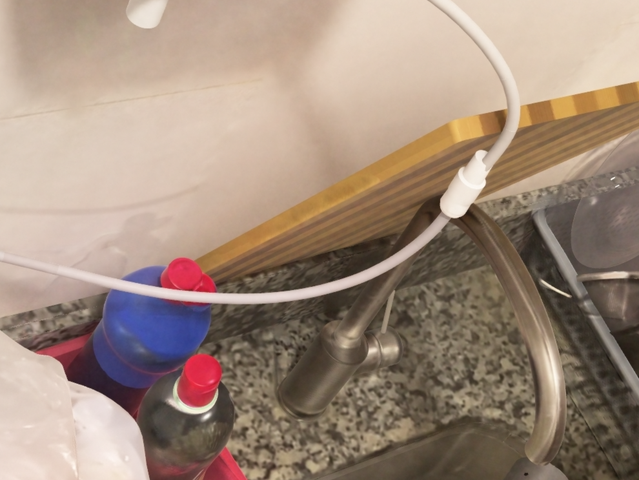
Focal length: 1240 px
> Tell me if the steel tap mixer at pixel (387, 339) is nearer to the camera than 80 in.
yes
> What's the camera depth reading for the spot at (22, 446)? In inches, please. No need to be exact. Leave out the unit.
28
> what depth is the spot at (581, 438) at
In inches, please. No need to be exact. Leave out the unit.
49
> How much distance lies between the white connector at pixel (459, 205) and the spot at (245, 242), point to point? In inches, please. No need to be exact. Leave out the unit.
8
> In this picture, how far from the camera is the white connector at pixel (459, 205)? In inches, please. No need to be exact. Leave out the unit.
28
> Is the spot at (596, 364) more remote from the camera than the spot at (245, 242)?
yes
> Who's closer to the camera, the spot at (197, 99) or the spot at (390, 128)?
spot at (197, 99)
